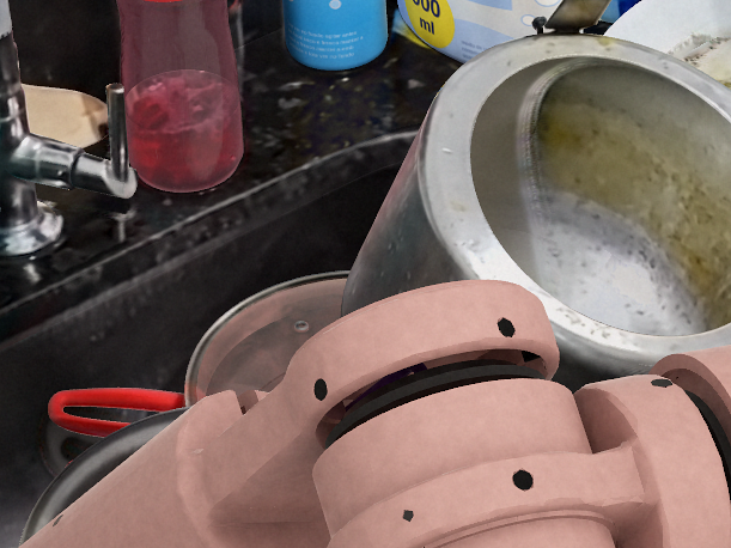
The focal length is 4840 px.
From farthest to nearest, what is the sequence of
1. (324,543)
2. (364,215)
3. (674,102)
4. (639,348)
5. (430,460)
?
1. (364,215)
2. (674,102)
3. (639,348)
4. (324,543)
5. (430,460)

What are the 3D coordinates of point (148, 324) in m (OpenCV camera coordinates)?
(-0.111, 0.026, 2.483)

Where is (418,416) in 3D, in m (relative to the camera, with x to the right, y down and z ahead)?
(0.016, 0.043, 1.447)

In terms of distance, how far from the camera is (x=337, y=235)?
2541mm

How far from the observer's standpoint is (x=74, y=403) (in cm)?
242.8

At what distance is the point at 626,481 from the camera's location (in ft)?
4.780

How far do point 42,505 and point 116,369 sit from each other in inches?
10.17

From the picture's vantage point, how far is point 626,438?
1.467 metres

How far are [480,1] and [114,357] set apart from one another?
0.273 m

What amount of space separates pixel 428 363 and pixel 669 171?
2.901 feet

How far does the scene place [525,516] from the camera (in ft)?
4.711

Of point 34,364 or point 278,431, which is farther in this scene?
point 34,364

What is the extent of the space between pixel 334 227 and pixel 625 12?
0.201 meters

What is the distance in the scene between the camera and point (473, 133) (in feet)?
7.777

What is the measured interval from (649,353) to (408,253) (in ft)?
0.418

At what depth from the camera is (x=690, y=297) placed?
2419mm

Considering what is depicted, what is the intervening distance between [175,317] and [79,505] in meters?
0.903

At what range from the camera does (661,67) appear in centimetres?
232.8

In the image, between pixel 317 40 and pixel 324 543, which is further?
pixel 317 40

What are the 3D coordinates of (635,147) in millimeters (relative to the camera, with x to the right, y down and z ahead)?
(133, -62, 2389)

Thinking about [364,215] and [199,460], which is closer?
[199,460]

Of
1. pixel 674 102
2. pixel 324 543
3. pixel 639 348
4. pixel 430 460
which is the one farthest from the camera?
pixel 674 102

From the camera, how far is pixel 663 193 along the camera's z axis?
2401 millimetres
